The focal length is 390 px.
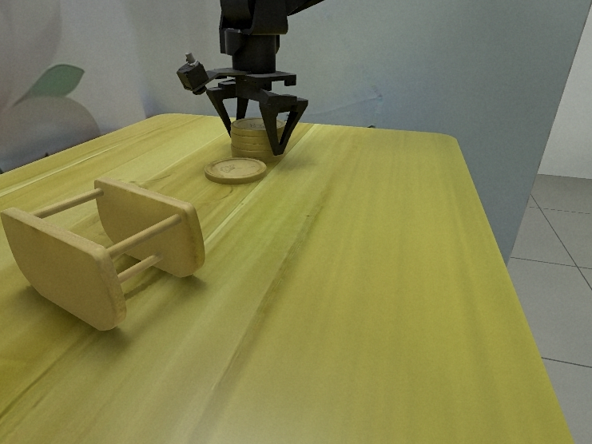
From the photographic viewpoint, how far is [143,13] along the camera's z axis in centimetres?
73.1

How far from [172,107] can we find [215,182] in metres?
0.44

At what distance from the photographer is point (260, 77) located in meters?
0.46

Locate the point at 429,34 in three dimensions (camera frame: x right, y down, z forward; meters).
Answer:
(0.227, -0.319, 0.660)

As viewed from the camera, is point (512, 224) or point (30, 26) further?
point (512, 224)

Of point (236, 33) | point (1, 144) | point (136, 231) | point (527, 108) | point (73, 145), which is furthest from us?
point (527, 108)

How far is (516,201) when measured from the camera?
29.37 inches

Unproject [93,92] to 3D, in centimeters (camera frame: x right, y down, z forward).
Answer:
(-33.1, -21.1, 63.4)

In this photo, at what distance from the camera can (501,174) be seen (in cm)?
73.1

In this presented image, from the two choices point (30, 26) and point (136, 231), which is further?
point (30, 26)

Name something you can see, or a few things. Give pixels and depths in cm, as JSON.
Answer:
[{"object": "light wooden coaster holder", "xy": [47, 253], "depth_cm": 24.4}]

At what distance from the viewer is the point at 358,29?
2.257ft

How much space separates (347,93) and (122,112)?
0.42 metres

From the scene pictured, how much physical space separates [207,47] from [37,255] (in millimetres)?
642

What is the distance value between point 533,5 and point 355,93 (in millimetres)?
306

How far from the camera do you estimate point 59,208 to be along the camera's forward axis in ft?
0.93

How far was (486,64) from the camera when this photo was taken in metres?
0.66

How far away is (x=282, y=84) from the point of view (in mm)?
778
